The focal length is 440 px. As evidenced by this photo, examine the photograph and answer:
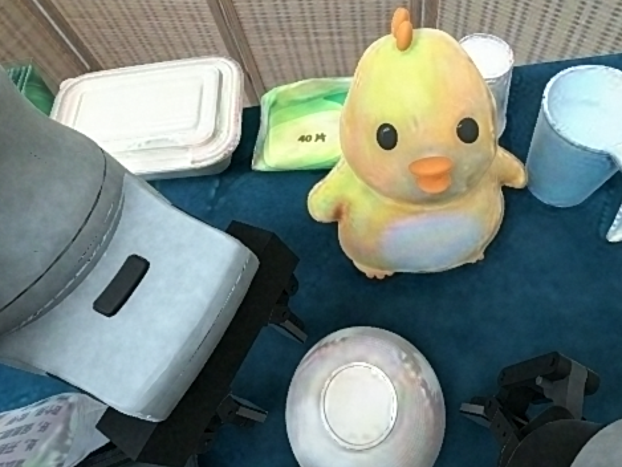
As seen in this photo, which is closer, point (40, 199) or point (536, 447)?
point (40, 199)

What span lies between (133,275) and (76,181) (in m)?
0.04

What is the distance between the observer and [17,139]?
148mm

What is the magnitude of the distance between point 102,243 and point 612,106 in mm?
361

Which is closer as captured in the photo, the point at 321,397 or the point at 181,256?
the point at 181,256

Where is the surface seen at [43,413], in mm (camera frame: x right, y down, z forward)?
(-157, 105, 298)

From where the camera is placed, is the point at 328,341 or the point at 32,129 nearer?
the point at 32,129

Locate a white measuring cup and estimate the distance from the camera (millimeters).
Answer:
[601,114], 326 millimeters

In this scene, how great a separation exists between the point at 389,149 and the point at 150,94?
285 millimetres

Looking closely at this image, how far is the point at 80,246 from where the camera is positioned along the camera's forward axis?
16.3 cm

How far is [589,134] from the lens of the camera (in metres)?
0.35

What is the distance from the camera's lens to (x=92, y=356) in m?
0.15

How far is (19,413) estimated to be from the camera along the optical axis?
1.020ft

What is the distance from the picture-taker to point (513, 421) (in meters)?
0.24

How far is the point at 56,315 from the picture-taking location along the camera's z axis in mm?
162

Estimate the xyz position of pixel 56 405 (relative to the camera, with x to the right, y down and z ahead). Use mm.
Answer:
(-153, 103, 303)

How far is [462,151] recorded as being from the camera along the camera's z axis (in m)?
0.24

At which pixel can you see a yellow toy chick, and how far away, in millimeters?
(436, 134), 231 millimeters

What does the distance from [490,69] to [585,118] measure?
0.09m
